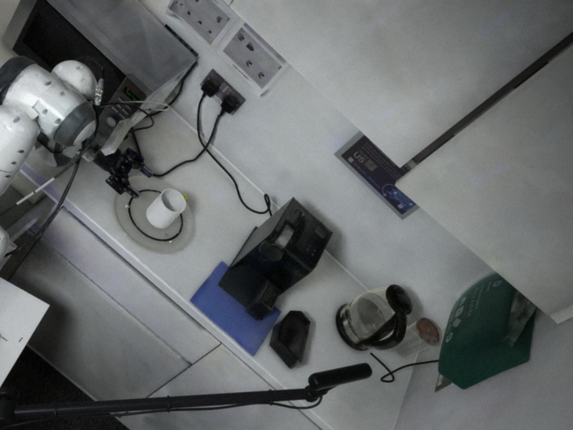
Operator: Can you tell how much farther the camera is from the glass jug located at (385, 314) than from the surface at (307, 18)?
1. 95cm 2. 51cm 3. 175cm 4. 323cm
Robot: 2
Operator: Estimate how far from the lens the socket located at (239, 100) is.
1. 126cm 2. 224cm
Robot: 2
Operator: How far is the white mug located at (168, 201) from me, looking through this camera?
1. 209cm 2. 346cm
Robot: 1
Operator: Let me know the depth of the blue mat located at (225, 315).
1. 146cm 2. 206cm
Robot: 2
